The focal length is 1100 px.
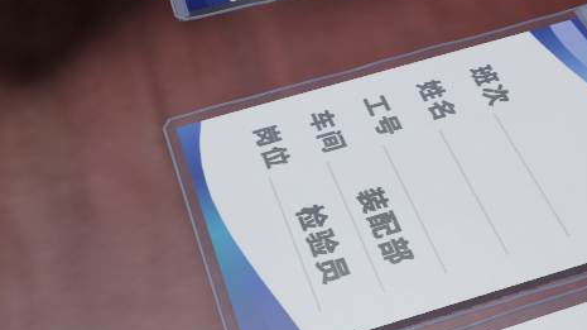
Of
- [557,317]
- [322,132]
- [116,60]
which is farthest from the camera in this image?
[116,60]

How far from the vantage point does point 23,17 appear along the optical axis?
277 millimetres

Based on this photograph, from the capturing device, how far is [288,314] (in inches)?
8.19

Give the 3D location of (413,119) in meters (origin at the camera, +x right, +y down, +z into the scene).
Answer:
(0.026, -0.010, 0.239)

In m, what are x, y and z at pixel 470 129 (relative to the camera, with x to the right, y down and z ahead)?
(0.038, -0.008, 0.235)

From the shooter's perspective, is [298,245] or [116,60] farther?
[116,60]

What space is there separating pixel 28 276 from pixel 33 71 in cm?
6.1

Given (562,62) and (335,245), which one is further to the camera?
(562,62)

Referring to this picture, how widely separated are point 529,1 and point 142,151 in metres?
0.100

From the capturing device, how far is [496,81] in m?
0.244

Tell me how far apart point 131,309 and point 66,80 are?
2.75 inches

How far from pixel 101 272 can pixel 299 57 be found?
0.236 feet

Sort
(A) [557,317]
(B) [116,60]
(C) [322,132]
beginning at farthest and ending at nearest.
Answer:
1. (B) [116,60]
2. (C) [322,132]
3. (A) [557,317]

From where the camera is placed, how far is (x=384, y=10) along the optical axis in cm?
26.7

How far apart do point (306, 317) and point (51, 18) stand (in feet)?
0.375

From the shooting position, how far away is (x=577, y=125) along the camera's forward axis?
23.3 centimetres

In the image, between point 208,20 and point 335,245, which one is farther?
point 208,20

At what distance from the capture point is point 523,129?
0.767 ft

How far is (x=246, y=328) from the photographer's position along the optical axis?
0.207 meters

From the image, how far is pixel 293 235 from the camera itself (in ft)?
0.723

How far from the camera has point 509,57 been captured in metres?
0.249

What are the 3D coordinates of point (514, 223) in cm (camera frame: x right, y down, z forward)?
(4.4, 1.1, 21.8)
